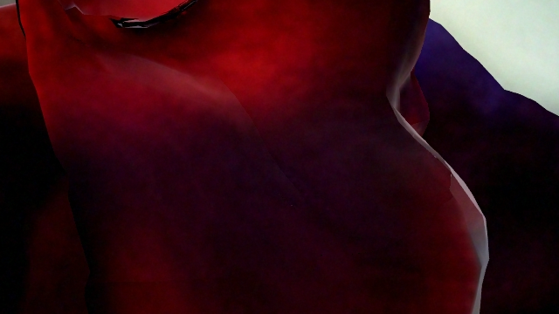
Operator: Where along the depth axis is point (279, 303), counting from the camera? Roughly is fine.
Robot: I'd estimate 9 cm.
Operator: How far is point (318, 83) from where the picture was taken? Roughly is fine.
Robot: Approximately 13 cm.
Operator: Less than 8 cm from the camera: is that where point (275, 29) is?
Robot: No.
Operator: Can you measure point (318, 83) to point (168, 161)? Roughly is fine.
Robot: That's roughly 5 cm.
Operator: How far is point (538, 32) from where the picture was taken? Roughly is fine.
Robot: The camera is 23 cm from point (538, 32).
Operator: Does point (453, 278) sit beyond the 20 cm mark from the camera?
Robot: No.
